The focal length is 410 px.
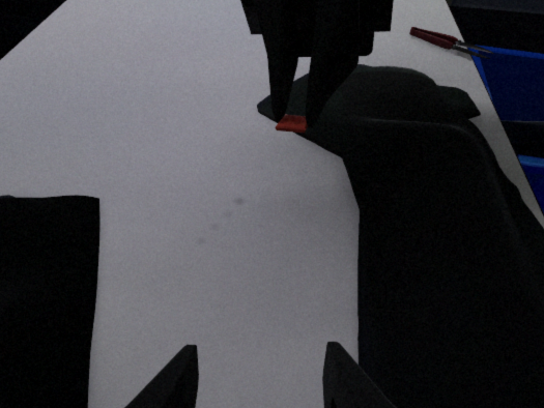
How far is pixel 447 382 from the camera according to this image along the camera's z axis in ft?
0.713

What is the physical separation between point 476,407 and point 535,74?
2.492 feet

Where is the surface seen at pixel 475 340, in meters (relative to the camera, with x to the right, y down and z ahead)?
(0.120, 0.081, 0.234)

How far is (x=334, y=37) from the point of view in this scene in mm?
240

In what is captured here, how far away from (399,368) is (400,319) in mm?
34

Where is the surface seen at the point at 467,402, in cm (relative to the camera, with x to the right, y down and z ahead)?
(10.4, 10.6, 20.8)

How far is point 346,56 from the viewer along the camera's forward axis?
27.7 cm

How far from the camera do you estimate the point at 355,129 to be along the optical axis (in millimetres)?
385

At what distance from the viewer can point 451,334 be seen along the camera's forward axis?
0.783 ft

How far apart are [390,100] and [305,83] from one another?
9.6cm

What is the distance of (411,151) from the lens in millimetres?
339

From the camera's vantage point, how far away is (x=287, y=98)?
268 mm

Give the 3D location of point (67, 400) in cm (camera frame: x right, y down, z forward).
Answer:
(-11.0, 10.8, 21.4)

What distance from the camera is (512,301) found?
0.822 ft

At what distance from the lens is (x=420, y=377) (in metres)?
0.222

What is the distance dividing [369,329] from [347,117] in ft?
0.754
